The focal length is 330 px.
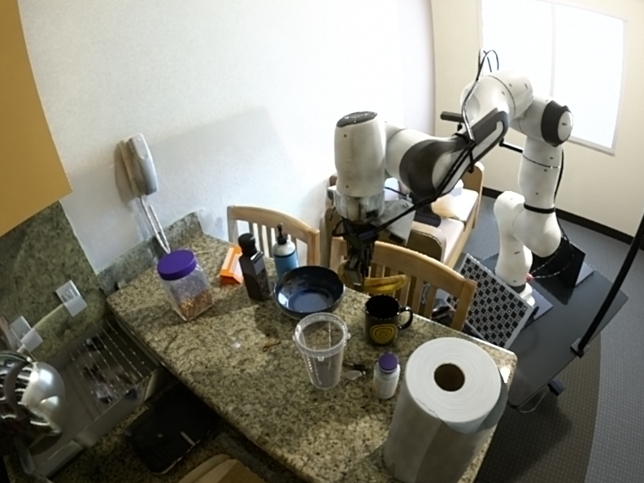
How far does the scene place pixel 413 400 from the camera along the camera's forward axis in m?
0.341

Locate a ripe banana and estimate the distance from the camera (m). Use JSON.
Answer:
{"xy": [393, 281], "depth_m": 0.686}

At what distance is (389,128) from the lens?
0.525 m

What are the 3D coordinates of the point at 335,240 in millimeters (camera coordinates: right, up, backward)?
(42, 4, -1039)

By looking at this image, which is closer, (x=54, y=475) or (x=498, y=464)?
(x=54, y=475)

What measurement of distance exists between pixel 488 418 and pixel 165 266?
0.810 m

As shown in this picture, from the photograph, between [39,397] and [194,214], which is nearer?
[39,397]

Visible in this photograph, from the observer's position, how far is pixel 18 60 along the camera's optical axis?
369mm

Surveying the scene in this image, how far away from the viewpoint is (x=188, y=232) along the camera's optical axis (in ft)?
3.978

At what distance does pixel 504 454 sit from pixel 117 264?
1927 millimetres

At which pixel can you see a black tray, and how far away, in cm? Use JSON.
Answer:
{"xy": [192, 421], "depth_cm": 69.9}

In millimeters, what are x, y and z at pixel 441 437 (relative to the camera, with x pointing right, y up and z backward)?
(150, -229, -327)

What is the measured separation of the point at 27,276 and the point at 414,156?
3.527ft

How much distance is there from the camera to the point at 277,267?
94.1 centimetres

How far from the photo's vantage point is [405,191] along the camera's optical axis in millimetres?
2432

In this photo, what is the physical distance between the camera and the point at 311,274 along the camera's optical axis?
935 mm

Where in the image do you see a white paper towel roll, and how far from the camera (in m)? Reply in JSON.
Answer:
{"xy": [439, 389], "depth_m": 0.349}

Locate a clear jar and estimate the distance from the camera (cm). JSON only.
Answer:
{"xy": [186, 296], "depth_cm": 82.0}

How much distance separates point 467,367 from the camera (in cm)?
37.0

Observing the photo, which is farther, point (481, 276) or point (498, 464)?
point (498, 464)

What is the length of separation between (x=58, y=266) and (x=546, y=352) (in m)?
1.634

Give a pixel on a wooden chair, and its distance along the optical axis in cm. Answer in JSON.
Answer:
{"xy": [439, 278], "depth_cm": 87.7}
